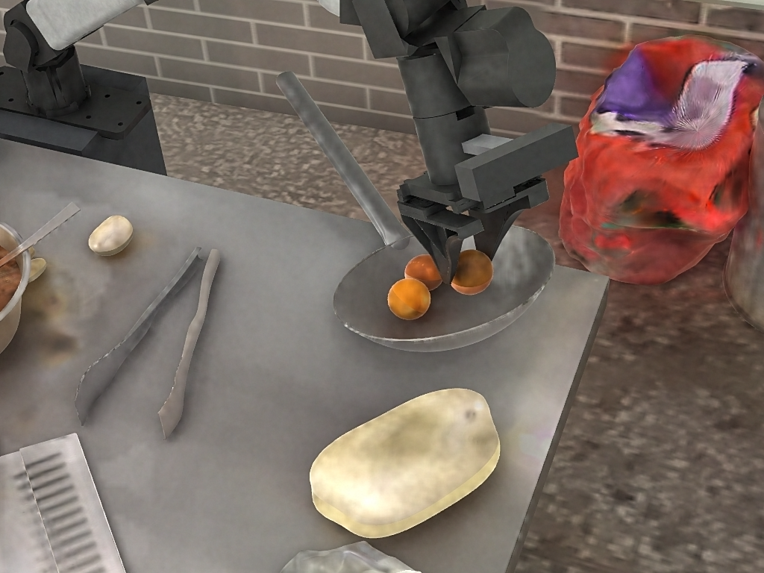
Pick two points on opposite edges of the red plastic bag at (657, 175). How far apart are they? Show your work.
True span ~ 45.1 cm
Endpoints: (643, 284), (677, 36)
Span in the image = sqrt((677 - 643)**2 + (284 - 36)**2) = 250 px
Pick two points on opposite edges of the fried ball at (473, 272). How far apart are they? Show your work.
True span ~ 3.8 cm
Endpoints: (467, 294), (480, 251)
Span in the image = sqrt((480 - 467)**2 + (294 - 251)**2) = 45 px
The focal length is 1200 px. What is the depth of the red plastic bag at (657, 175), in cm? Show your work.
Depth = focal length * true span / span in the image = 1200 * 45.1 / 250 = 216.5 cm
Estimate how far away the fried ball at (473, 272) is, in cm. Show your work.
Depth = focal length * true span / span in the image = 1200 * 3.8 / 45 = 101.3 cm
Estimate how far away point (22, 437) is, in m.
0.998
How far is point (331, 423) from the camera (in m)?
0.995
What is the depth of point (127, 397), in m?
1.024
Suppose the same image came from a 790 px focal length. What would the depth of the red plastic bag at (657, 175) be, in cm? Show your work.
Depth = focal length * true span / span in the image = 790 * 45.1 / 250 = 142.5 cm
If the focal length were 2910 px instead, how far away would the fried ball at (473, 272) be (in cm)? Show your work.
Depth = focal length * true span / span in the image = 2910 * 3.8 / 45 = 245.7 cm
